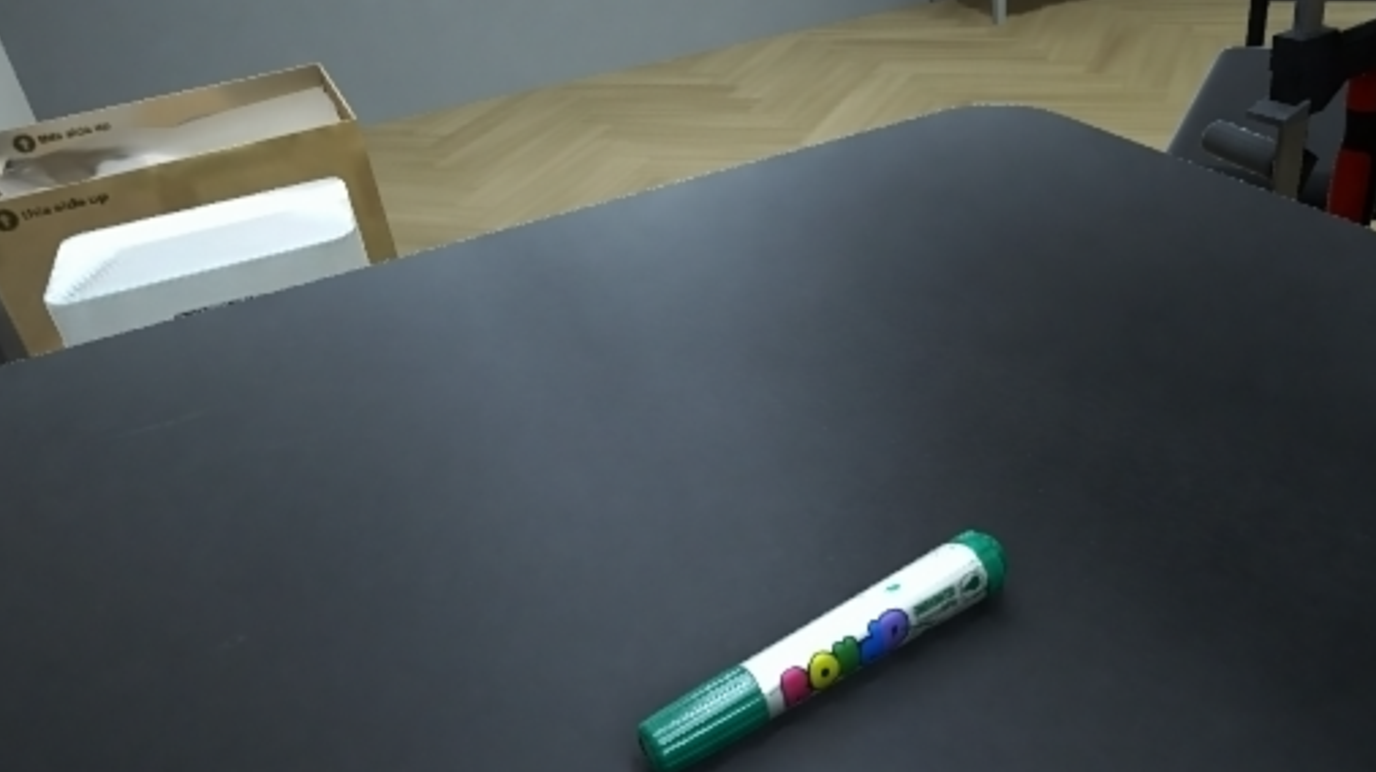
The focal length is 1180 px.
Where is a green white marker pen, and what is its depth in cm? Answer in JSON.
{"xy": [809, 672], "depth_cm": 31.3}
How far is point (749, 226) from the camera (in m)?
0.610
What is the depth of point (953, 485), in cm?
40.0
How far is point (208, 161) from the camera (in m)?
1.684
